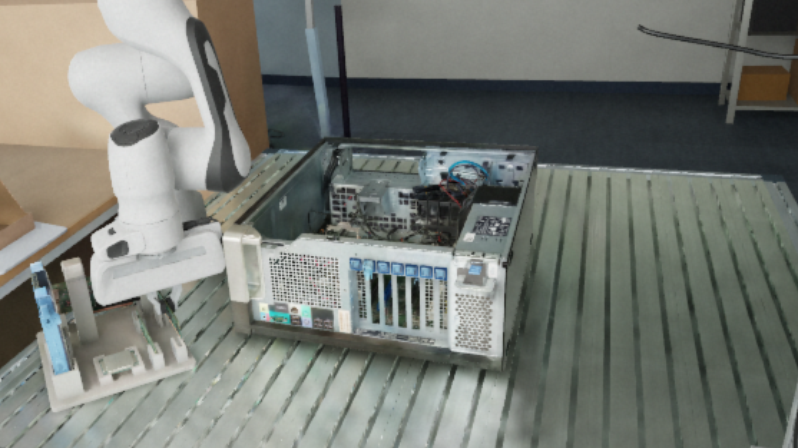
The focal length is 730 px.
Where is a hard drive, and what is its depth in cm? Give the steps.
Position in the image: (49, 304)
Endpoints: (36, 261), (63, 372)
Size in pixels = sqrt((63 - 36)^2 + (372 - 261)^2) = 114 px
Real size ≈ 16.6 cm
Depth = focal length * real size / size in pixels = 730 * 16.6 / 114 = 106.3 cm
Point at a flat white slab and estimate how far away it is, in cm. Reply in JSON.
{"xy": [6, 259], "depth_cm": 162.5}
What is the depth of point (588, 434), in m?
0.891
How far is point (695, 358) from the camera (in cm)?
100.8
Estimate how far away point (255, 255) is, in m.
1.132
